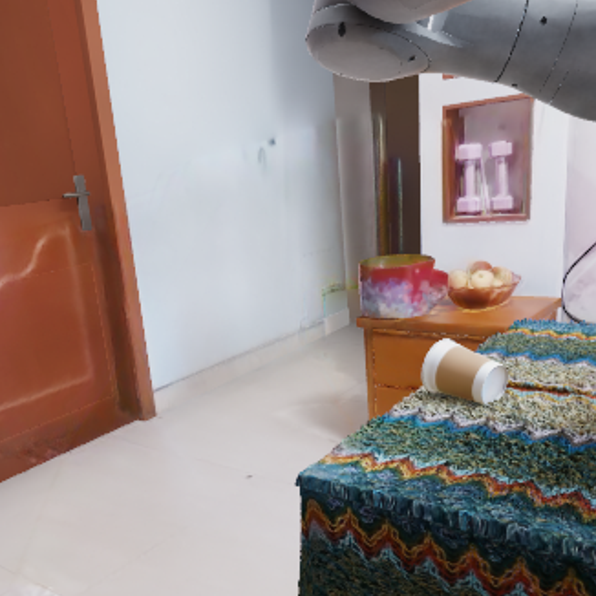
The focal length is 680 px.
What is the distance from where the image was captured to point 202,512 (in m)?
2.061

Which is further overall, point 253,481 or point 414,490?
point 253,481

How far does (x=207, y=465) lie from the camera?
2408mm

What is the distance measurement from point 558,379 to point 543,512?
360mm

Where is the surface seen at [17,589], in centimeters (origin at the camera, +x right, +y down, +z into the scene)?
(-75.3, 78.5, 169.6)

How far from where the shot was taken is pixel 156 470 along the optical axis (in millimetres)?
2390

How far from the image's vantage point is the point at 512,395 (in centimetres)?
92.4

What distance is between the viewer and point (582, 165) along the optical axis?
7.735 feet

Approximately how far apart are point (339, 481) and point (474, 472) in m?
0.136

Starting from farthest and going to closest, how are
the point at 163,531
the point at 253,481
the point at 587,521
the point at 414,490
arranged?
the point at 253,481
the point at 163,531
the point at 414,490
the point at 587,521

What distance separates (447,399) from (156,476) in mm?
1660

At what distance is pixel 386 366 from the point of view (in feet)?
7.498

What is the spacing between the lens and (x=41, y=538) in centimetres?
195.6

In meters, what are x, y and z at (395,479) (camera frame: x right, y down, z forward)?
(0.098, 0.189, 0.704)

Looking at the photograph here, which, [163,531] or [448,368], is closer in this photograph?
[448,368]

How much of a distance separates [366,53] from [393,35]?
0.094 ft

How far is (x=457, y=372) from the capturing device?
0.892 m

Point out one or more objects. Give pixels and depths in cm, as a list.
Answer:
- paper cup (452, 370): 89.7 cm
